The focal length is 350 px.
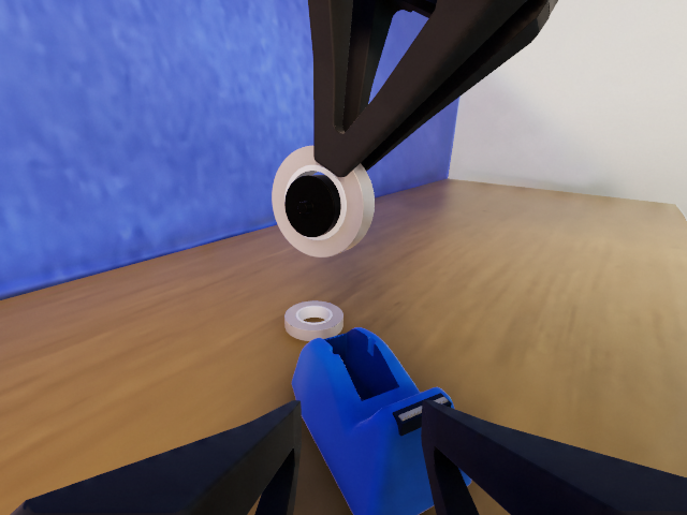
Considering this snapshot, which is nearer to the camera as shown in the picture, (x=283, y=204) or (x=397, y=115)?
(x=397, y=115)

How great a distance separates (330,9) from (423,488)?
0.606 feet

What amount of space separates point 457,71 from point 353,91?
38mm

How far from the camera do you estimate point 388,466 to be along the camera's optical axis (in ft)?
0.465

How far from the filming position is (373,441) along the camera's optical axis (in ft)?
0.480

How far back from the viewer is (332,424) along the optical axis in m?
0.175

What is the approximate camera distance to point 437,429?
9.0 centimetres

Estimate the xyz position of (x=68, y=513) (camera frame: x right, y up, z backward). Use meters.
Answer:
(-0.027, -0.025, -0.035)

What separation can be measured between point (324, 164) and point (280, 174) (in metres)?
0.025

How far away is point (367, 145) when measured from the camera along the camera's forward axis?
0.119 metres

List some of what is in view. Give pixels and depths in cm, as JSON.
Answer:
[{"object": "white tape roll", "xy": [315, 330], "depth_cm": 27.0}, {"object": "black spindle", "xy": [313, 214], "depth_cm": 14.0}]

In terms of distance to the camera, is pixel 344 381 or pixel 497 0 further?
pixel 344 381

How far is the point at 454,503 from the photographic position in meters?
0.085

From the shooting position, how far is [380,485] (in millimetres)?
142

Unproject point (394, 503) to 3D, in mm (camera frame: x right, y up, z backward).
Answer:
(21, -102, -146)

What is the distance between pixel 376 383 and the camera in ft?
0.670

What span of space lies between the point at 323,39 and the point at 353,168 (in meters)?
0.042
